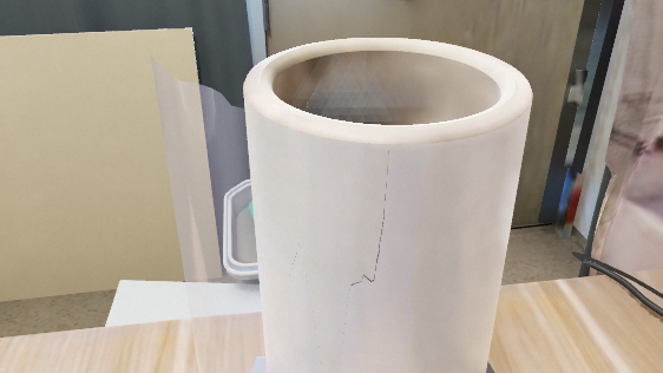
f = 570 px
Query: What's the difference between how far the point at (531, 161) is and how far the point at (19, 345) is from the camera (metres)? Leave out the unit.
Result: 1.49
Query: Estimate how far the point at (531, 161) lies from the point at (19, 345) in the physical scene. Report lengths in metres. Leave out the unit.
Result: 1.78
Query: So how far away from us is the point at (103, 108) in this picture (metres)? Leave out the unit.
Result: 1.54
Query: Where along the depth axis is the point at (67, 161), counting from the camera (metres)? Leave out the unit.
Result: 1.60
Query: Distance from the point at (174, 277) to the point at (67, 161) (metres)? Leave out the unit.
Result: 0.50
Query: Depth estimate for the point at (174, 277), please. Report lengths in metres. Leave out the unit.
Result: 1.86
